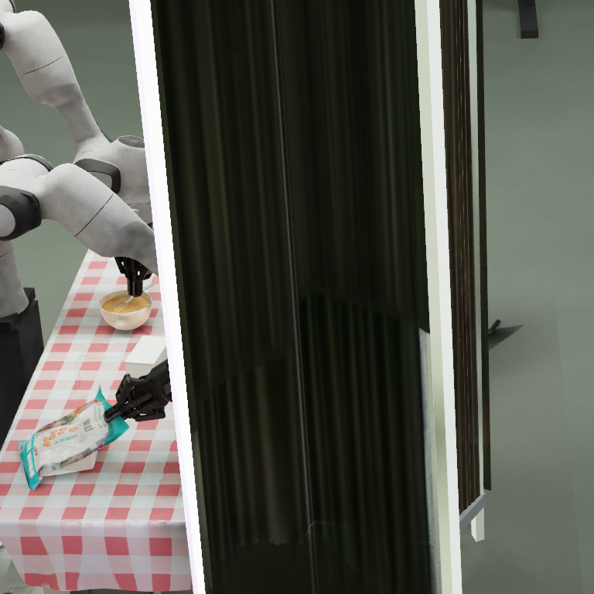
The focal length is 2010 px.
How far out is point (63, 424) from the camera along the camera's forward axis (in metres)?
3.883

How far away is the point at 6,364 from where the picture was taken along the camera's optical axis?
4425 millimetres

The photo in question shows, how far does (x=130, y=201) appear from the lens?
4.231 meters

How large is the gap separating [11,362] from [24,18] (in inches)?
30.75

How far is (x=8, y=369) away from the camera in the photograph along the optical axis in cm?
443.0

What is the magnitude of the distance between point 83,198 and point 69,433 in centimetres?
47.8

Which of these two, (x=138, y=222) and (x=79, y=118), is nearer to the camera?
(x=138, y=222)

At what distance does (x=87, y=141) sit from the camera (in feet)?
14.134

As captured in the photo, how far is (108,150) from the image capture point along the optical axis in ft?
13.820

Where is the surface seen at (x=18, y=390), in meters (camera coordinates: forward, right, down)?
(4.451, -0.617, 0.208)

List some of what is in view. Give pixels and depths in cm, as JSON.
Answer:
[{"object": "bowl", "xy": [137, 319], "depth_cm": 430.3}]

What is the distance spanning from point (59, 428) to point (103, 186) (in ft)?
1.636

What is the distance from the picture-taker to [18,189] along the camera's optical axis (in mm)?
3640

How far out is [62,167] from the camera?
12.019ft

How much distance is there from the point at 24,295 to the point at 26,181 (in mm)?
797

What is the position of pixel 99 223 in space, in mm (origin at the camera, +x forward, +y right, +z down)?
(3649, -358, -134)

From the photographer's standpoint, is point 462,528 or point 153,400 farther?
point 462,528

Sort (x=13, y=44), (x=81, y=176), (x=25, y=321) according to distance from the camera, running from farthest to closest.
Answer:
(x=25, y=321), (x=13, y=44), (x=81, y=176)
